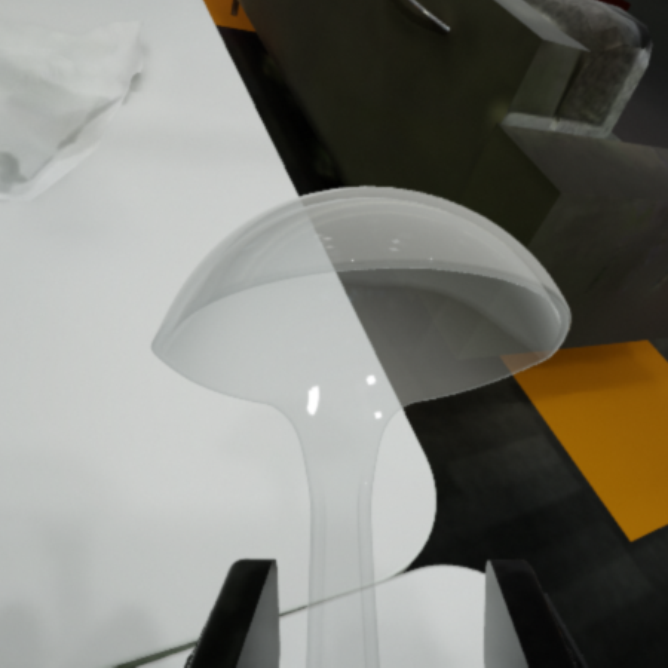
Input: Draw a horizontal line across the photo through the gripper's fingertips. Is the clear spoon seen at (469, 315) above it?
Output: Yes.
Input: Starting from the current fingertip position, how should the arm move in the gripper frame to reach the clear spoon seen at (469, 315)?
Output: 0.6 inches right, 1.9 inches up and 0.5 inches forward to reach the clear spoon.
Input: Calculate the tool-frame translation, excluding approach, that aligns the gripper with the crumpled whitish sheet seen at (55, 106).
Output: The sideways and vertical offset from the gripper's axis to the crumpled whitish sheet seen at (55, 106) is 8.9 inches left and 5.8 inches up.
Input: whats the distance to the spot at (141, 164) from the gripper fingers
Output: Something like 14.2 inches.
